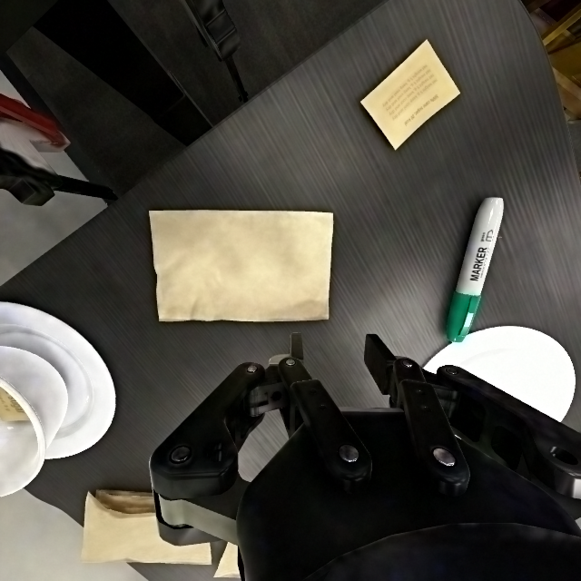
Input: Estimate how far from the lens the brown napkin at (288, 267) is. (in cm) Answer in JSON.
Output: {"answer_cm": 23}
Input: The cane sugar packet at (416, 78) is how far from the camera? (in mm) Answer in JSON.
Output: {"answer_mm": 186}
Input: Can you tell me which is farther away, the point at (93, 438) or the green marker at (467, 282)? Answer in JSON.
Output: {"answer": "point at (93, 438)"}
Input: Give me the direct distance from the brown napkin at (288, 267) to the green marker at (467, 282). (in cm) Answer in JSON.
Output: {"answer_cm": 17}
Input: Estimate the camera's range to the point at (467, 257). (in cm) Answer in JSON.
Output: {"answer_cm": 22}
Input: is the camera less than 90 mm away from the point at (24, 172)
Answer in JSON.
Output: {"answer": false}
